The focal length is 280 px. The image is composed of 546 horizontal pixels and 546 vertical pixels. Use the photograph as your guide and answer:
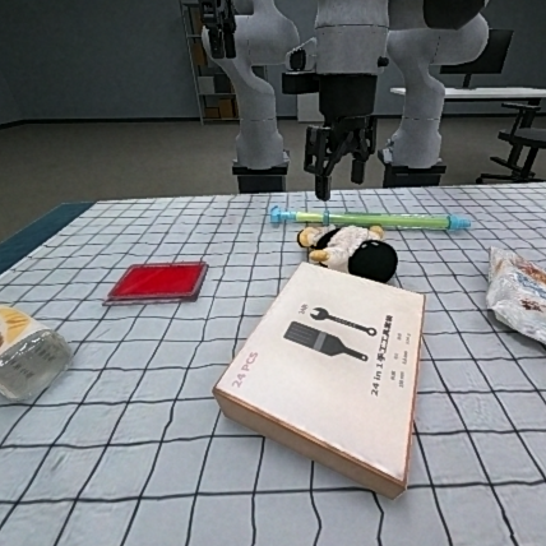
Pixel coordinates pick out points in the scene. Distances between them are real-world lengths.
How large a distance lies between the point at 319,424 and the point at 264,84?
81.6 centimetres

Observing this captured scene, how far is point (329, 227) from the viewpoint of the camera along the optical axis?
484mm

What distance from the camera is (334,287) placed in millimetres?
362

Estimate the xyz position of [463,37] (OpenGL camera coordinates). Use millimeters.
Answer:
(476, 586, -579)

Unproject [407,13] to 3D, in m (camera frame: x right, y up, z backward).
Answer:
(0.164, 0.316, -0.287)

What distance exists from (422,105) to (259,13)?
49.8cm

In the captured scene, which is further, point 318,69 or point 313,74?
point 313,74

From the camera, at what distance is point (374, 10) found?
0.26m

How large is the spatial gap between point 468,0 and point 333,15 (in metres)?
0.15

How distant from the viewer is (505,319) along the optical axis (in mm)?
340

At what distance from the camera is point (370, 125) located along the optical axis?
391mm

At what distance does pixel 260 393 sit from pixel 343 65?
1.152ft

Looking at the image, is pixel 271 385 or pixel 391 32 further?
pixel 391 32

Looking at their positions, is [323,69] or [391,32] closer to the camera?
[323,69]

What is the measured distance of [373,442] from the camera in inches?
9.20

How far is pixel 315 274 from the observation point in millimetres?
382

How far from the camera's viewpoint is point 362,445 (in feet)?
0.76
